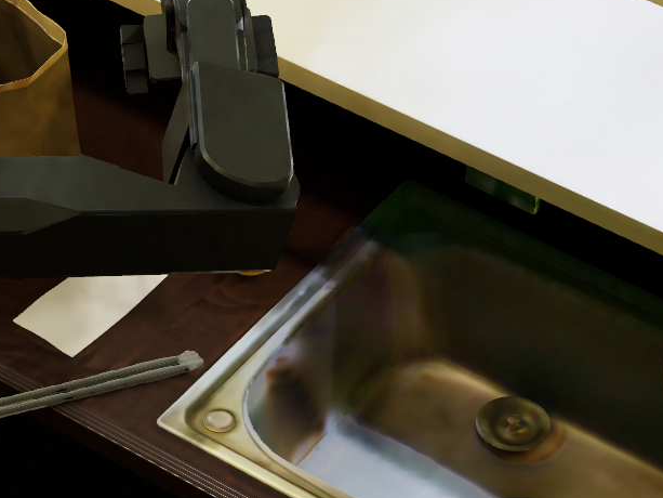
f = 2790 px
### Estimate the camera's range to the white paper napkin located at (62, 322).
2.85 metres

### i need the depth for the pale grey utensil located at (105, 381)
2.79 metres

### How far off is the sink drain plug located at (505, 418) from whoever took this picture?
2.99 metres

### The point at (329, 227): less than 6 metres from camera? Return a boolean.
true

### depth from camera for the point at (79, 132)
3.07 metres

### i need the depth for the point at (20, 259)
2.18 metres

### Depth reading at the point at (302, 147)?
3.05 metres

### For this image, determine the depth of the point at (203, 277).
2.90 metres

